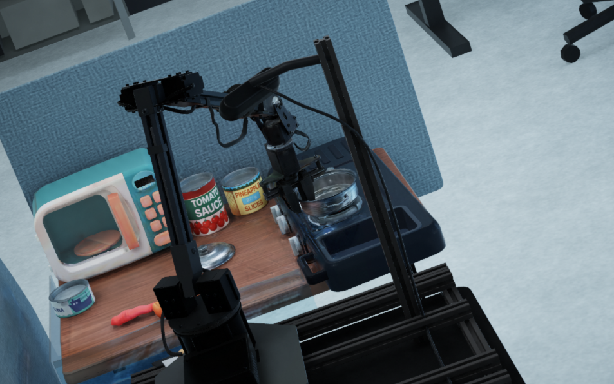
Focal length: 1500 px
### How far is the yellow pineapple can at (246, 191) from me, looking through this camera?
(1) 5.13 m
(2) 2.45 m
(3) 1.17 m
2

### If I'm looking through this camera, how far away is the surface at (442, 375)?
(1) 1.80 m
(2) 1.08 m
1

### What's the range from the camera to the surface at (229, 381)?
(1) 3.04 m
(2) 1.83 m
2

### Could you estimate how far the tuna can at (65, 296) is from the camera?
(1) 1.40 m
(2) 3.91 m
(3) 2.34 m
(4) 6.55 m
3

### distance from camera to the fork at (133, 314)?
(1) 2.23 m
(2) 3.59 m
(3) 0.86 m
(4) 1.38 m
1

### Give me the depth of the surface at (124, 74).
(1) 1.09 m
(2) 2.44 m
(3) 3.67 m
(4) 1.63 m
2

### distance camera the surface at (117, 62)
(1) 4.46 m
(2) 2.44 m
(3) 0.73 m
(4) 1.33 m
2

